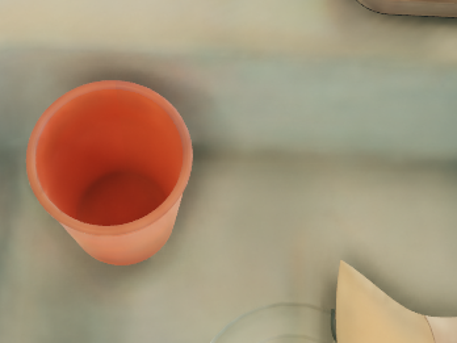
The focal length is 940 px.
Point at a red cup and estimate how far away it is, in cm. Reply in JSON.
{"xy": [103, 159], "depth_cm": 28.1}
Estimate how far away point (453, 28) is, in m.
0.250
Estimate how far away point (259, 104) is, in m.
0.270
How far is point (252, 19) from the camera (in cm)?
25.0
